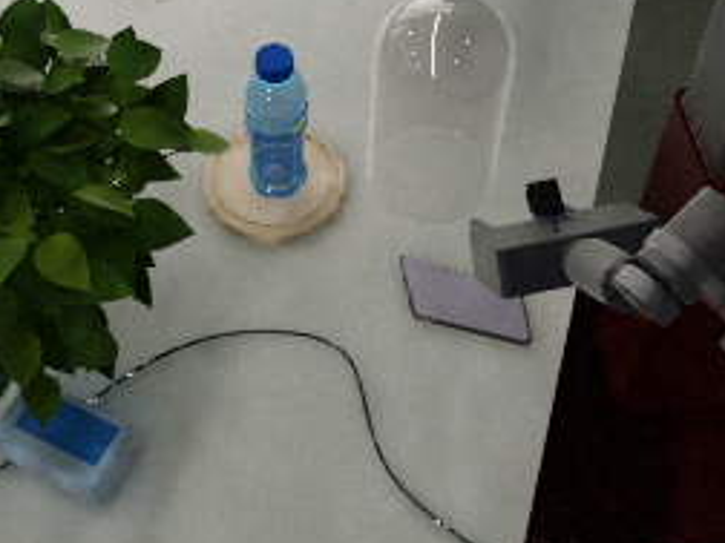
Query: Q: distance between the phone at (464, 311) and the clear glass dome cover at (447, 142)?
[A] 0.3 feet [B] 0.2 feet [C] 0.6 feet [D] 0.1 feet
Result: [C] 0.6 feet
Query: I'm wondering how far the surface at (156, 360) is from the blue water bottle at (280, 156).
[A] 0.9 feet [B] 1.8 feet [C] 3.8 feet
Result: [A] 0.9 feet
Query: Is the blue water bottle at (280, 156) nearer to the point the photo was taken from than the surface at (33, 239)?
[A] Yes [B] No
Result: [B] No
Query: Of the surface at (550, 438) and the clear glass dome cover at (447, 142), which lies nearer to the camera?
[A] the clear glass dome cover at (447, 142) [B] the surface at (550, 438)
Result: [A] the clear glass dome cover at (447, 142)
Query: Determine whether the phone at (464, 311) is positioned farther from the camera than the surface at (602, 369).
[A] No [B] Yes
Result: [A] No
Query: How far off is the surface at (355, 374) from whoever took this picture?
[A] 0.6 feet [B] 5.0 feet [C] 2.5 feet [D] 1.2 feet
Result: [B] 5.0 feet
